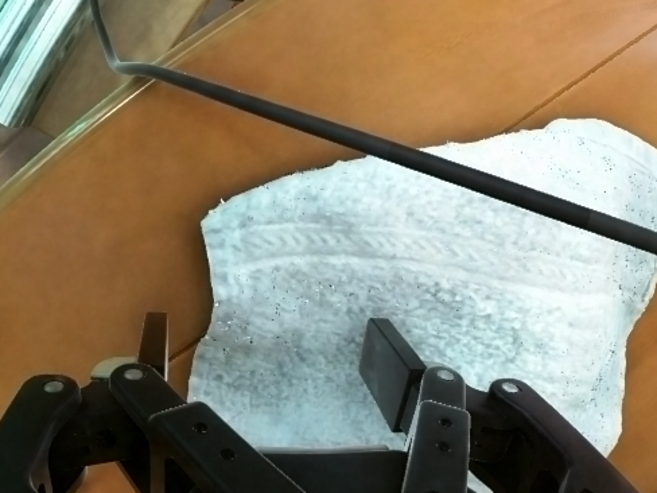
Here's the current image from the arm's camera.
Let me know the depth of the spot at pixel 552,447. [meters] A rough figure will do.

0.11 m

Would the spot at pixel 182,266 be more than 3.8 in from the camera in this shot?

yep

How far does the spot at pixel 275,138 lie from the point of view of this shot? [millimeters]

167 mm

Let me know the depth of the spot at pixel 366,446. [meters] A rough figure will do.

0.10 m

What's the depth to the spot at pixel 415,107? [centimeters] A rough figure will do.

18 cm

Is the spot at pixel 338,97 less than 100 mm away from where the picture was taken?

nope

